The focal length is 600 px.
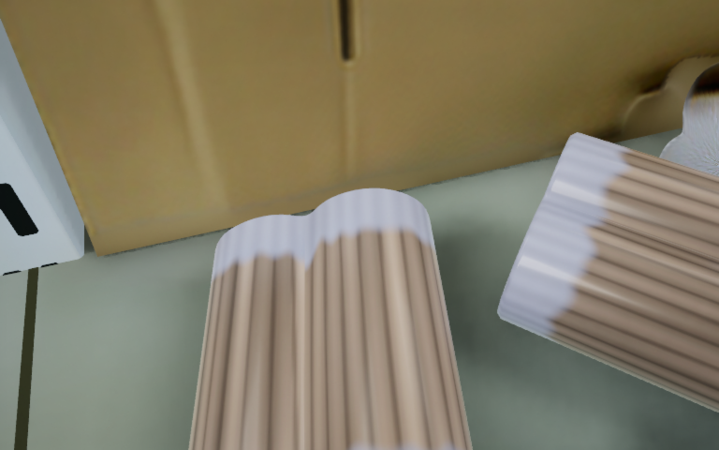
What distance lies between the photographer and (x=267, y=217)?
0.136 meters

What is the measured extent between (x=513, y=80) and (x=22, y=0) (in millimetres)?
130

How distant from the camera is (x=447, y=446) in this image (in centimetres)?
9.7

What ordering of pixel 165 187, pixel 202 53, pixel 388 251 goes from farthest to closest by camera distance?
1. pixel 165 187
2. pixel 202 53
3. pixel 388 251

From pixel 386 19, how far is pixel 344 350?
91mm

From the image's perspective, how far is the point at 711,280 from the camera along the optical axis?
4.84 inches

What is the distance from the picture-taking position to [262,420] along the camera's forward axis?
0.105 meters

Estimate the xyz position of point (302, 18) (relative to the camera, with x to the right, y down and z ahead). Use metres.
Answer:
(-0.014, -0.051, 0.150)

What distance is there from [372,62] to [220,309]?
80 mm

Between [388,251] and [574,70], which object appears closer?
[388,251]

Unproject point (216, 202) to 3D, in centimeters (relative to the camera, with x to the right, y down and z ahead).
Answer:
(-4.3, -0.7, 17.9)

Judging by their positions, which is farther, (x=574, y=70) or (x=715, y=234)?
(x=574, y=70)

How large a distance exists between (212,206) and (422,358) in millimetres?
97

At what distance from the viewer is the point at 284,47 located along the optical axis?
15.3cm

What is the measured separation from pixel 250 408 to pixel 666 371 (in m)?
0.085

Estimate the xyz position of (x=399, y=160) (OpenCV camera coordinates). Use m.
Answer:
(0.013, -0.020, 0.190)

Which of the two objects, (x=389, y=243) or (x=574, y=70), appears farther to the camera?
(x=574, y=70)

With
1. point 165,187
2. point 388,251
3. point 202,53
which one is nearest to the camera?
point 388,251

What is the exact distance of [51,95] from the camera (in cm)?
14.3

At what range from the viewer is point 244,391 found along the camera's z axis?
0.357ft

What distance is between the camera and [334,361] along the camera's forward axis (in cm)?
10.7

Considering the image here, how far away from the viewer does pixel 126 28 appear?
0.139 metres

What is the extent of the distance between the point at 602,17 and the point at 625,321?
98mm
